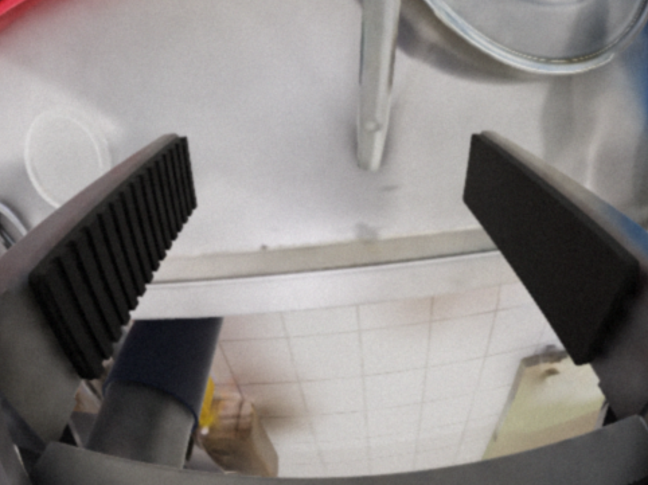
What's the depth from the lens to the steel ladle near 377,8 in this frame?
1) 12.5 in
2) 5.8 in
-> 2
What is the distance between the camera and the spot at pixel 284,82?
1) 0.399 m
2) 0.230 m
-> 2
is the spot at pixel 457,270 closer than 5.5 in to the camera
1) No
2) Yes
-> 1
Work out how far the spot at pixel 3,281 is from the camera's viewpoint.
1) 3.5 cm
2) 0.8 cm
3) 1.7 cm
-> 1
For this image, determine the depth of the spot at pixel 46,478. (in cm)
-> 1.8 cm
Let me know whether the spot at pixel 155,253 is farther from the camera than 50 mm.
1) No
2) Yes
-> 2
